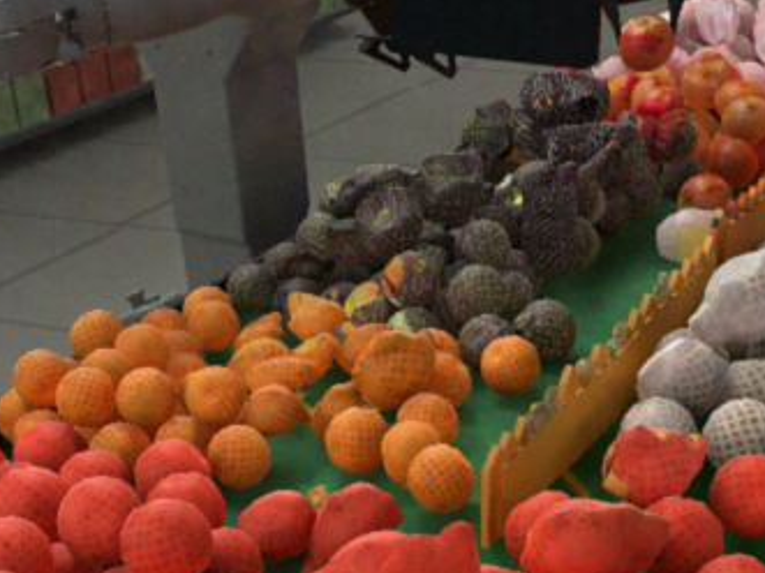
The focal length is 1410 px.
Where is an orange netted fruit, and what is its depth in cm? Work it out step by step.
Pixel: (373, 373)
Opposite edges: (365, 395), (425, 335)
Apparent size = √((425 − 365)² + (395 − 335)²) = 85 px
Actual size ≈ 9.3 cm
Distance from the camera = focal length × actual size / apparent size = 1410 × 9.3 / 85 = 154.3 cm
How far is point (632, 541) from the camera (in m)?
1.221
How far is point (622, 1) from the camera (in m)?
2.050
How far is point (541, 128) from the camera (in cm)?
210.6
